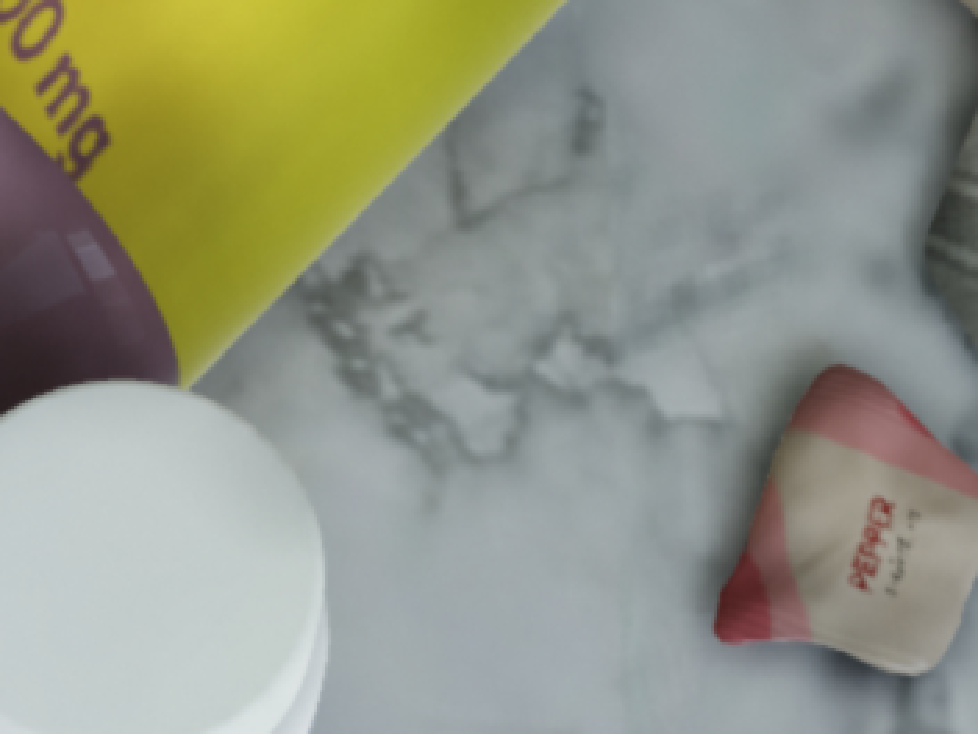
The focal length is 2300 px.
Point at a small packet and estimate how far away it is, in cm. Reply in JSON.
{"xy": [846, 479], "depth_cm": 36.7}
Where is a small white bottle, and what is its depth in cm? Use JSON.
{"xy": [156, 702], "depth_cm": 25.8}
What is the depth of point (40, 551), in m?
0.265
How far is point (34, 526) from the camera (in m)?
0.266
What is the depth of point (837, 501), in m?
0.366
